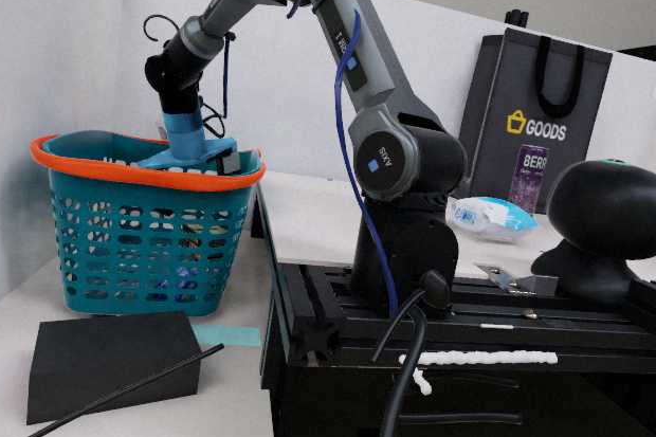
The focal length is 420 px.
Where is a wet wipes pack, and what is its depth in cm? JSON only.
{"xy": [478, 211], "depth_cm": 64.6}
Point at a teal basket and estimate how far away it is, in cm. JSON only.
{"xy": [151, 192], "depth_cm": 48.9}
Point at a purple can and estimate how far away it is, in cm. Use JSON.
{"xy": [527, 194], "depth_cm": 88.5}
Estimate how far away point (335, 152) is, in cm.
101.5
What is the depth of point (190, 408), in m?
0.396
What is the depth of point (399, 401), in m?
0.263
